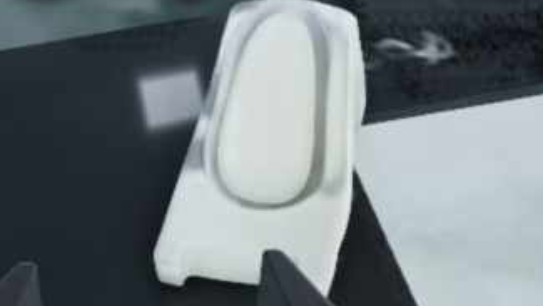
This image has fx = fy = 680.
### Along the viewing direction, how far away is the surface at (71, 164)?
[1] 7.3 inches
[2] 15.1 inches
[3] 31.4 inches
[2] 15.1 inches

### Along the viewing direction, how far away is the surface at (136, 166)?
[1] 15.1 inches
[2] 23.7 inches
[1] 15.1 inches

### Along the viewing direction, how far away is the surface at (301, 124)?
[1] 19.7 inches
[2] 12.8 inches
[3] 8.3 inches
[2] 12.8 inches

